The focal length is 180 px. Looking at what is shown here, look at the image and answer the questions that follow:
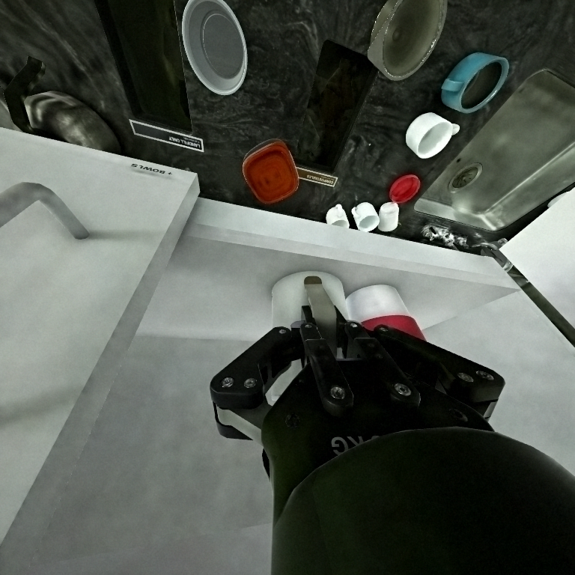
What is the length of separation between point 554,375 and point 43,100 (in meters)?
1.01

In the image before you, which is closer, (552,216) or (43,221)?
(43,221)

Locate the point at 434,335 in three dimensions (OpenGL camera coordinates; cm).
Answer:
(29.6, -9.7, -35.6)

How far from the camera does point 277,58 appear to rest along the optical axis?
400 millimetres

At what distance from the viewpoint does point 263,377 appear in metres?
0.10

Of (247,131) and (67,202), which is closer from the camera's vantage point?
(67,202)

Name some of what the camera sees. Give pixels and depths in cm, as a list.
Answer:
- white mug (419, 140): 46.0 cm
- translucent plastic tub (210, 26): 36.2 cm
- round tapered container (423, 20): 33.7 cm
- blue mug (485, 82): 41.1 cm

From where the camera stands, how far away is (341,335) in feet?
0.43

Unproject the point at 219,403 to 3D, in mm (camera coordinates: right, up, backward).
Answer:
(-28, -48, -74)

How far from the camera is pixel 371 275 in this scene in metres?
0.21

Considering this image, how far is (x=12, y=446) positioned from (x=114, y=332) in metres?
0.04

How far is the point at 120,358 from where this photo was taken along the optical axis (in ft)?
0.31

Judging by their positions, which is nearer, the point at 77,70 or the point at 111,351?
the point at 111,351

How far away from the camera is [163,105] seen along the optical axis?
735 millimetres

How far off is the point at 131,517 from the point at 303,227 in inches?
18.11

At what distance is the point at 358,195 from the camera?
66.7 cm

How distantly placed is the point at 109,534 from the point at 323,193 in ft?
2.88

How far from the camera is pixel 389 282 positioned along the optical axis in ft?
0.74
